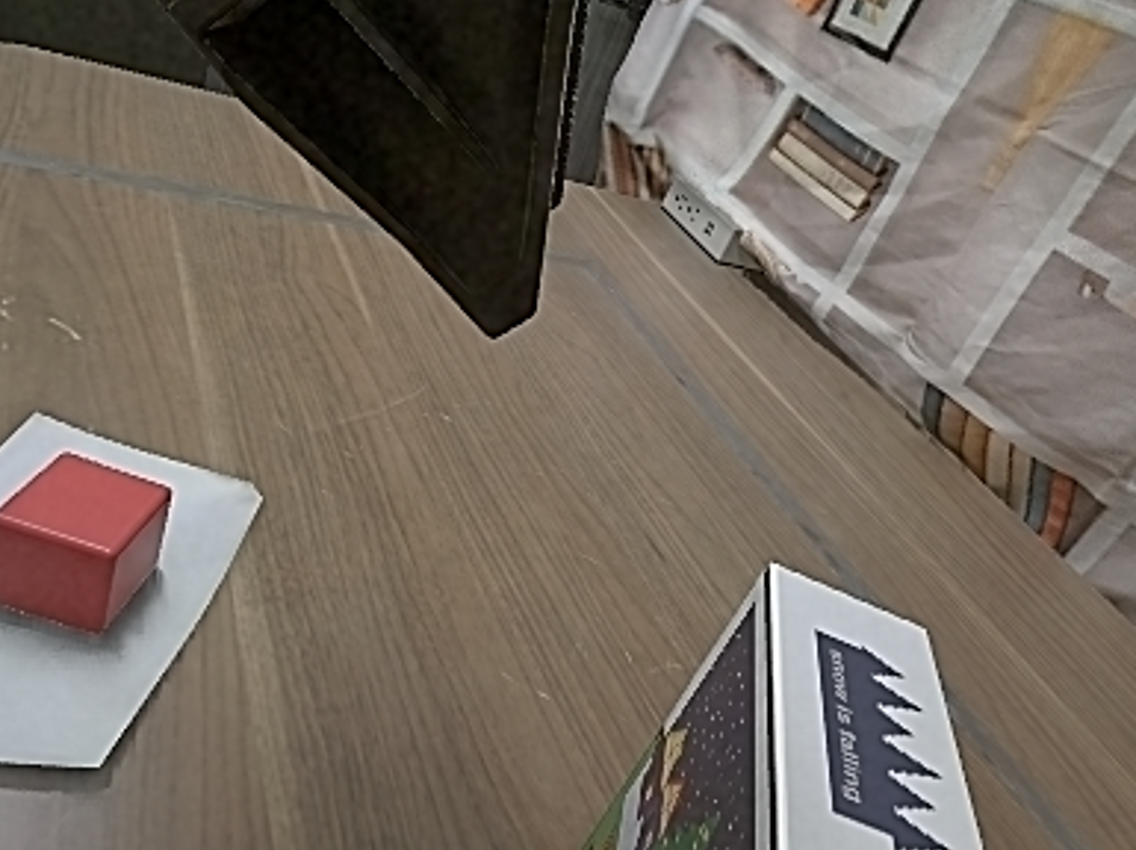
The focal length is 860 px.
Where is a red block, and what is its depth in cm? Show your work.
Position in the image: (81, 576)
Endpoints: (47, 619), (99, 463)
Size in the image = √((99 - 47)² + (619 - 463)²) = 164 px
True size ≈ 5.6 cm
Depth = focal length × true size / size in the image = 860 × 5.6 / 164 = 29.4 cm
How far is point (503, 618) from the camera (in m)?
0.399
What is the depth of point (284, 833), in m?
0.282
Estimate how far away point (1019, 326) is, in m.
0.725
